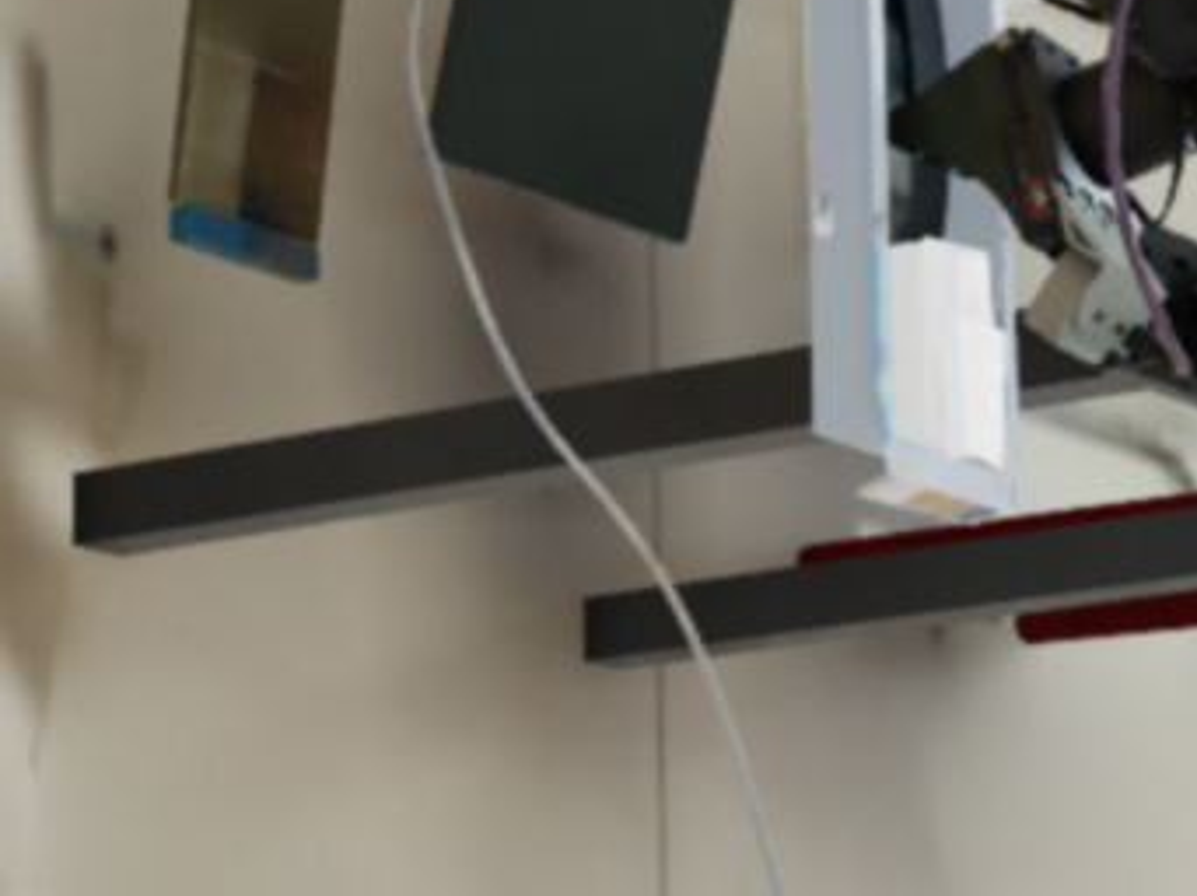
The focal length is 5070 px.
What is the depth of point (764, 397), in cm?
263.8
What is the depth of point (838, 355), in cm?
234.7
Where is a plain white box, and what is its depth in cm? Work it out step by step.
Pixel: (967, 407)
Opposite edges: (971, 315), (971, 458)
Apparent size = 458 − 315 = 143 px
Physical size ≈ 7.0 cm
Depth = focal length × physical size / apparent size = 5070 × 7.0 / 143 = 248.2 cm
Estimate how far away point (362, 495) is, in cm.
276.7
